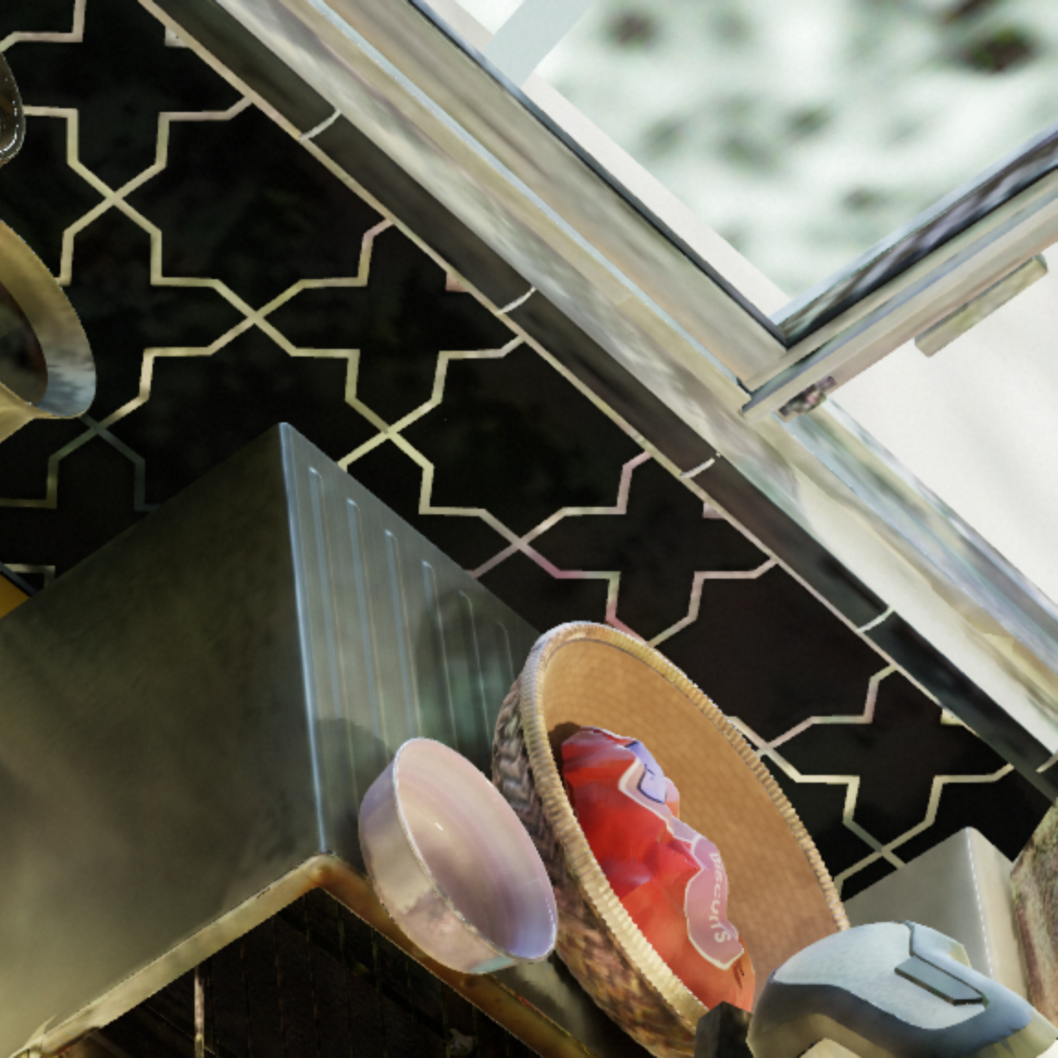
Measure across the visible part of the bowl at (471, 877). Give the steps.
Real size ≈ 10.6 cm
Edge pixels: (387, 767), (518, 964)
Size in the image = √((518 − 387)² + (964 − 767)²) = 237 px
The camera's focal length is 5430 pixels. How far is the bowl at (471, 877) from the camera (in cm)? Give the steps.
Depth = focal length × real size ÷ size in the image = 5430 × 10.6 ÷ 237 = 242.9 cm
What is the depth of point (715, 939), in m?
2.589
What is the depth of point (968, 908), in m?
2.912
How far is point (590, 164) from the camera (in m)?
2.829
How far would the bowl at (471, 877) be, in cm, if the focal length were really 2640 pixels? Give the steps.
Depth = focal length × real size ÷ size in the image = 2640 × 10.6 ÷ 237 = 118.1 cm
